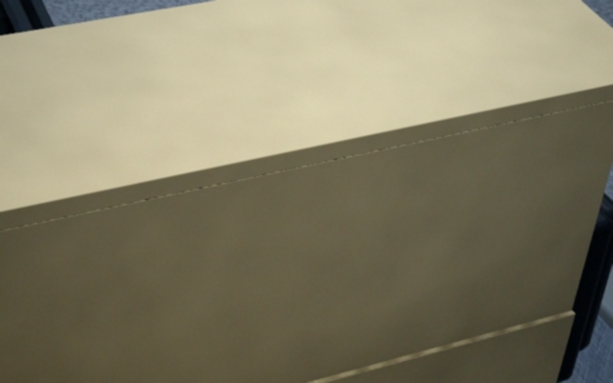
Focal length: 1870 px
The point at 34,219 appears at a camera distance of 0.697m.
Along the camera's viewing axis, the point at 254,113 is 0.759m out.
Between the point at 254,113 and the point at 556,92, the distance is 0.135m.
